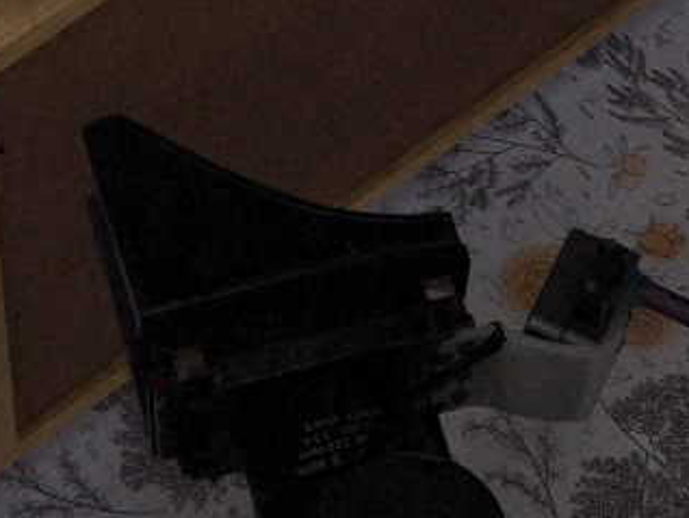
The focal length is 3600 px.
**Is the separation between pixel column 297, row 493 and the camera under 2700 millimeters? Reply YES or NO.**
YES

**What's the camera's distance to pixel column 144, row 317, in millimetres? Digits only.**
1076

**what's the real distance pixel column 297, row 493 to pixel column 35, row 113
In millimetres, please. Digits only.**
209

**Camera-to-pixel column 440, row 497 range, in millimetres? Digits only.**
1008

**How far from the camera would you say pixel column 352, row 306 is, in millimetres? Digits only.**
1102

